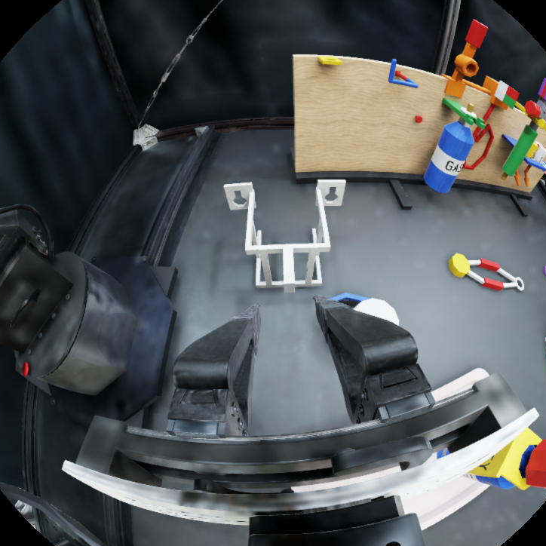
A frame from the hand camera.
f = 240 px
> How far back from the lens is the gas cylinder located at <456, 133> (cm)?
19.5 centimetres
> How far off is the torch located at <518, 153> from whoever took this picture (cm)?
16.6 centimetres
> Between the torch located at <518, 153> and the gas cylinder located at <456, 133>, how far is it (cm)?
10.3 centimetres
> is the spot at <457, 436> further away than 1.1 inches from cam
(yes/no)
yes
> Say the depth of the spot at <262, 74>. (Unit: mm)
329 millimetres
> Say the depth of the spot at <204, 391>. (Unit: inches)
2.8 inches
